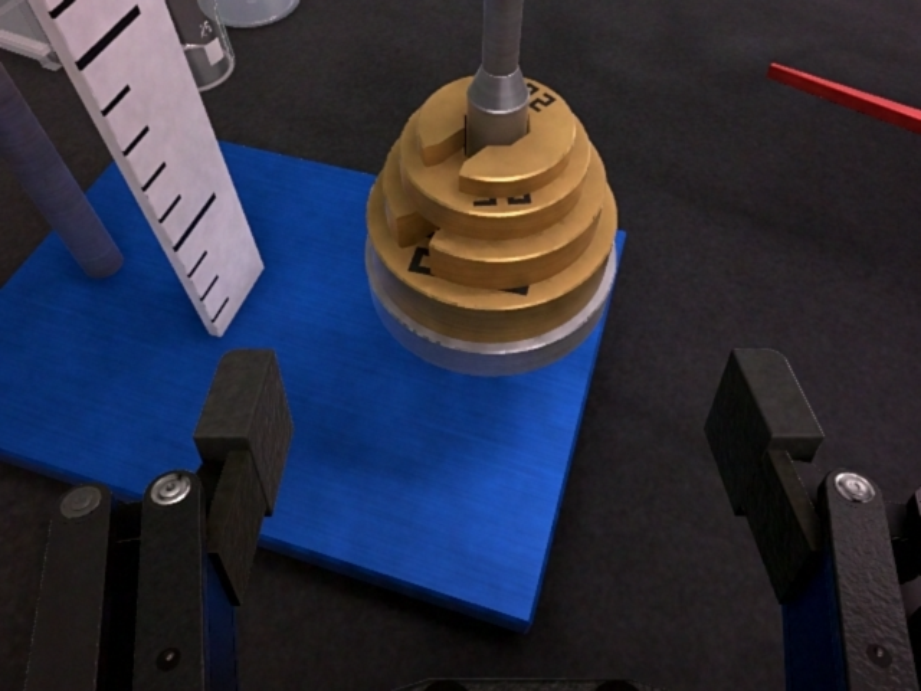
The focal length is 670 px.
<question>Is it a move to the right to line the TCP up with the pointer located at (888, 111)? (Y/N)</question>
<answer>Y.</answer>
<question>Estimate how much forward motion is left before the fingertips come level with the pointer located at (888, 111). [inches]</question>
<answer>2.0in forward.</answer>
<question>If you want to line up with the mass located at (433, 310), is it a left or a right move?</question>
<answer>My answer: left.</answer>
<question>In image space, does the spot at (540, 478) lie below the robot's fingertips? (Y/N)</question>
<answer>Y.</answer>
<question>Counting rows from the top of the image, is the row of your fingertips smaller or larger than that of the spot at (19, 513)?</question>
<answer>The row number is smaller for the fingertips.</answer>
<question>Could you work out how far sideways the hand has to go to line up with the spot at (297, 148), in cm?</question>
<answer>Roughly 7.0cm left for the spot at (297, 148).</answer>
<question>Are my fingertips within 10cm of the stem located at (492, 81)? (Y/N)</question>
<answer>Y.</answer>
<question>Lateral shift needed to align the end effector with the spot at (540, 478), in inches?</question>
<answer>From here, 0.5in right.</answer>
